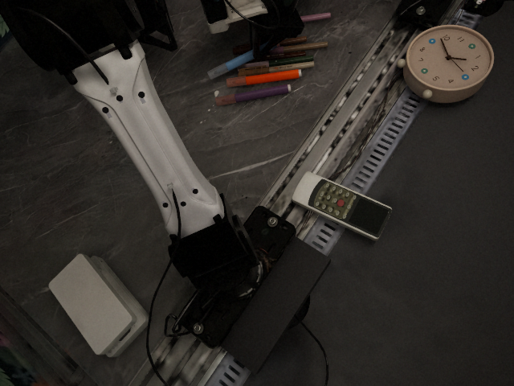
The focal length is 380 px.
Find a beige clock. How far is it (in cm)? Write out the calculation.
Location: (450, 57)
Edges: (413, 38), (480, 87)
Size in the image = sqrt((480 - 413)^2 + (87 - 38)^2) = 83 px
Real size ≈ 12.6 cm
Distance from the camera = focal length * real size / size in the image = 380 * 12.6 / 83 = 57.7 cm
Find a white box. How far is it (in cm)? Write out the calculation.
Location: (90, 289)
Edges: (66, 266), (130, 343)
Size in the image = sqrt((130 - 66)^2 + (343 - 266)^2) = 100 px
Real size ≈ 14.9 cm
Distance from the camera = focal length * real size / size in the image = 380 * 14.9 / 100 = 56.6 cm
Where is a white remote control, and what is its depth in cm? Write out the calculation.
Location: (348, 210)
Edges: (298, 185), (385, 225)
Size in the image = sqrt((385 - 298)^2 + (225 - 185)^2) = 96 px
Real size ≈ 13.7 cm
Distance from the camera = focal length * real size / size in the image = 380 * 13.7 / 96 = 54.2 cm
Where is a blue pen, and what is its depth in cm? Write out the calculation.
Location: (234, 62)
Edges: (226, 67), (252, 54)
Size in the image = sqrt((252 - 226)^2 + (67 - 54)^2) = 29 px
Real size ≈ 5.1 cm
Distance from the camera = focal length * real size / size in the image = 380 * 5.1 / 29 = 66.8 cm
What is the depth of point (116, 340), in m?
0.522
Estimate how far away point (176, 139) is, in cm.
37.9
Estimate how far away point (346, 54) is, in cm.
67.4
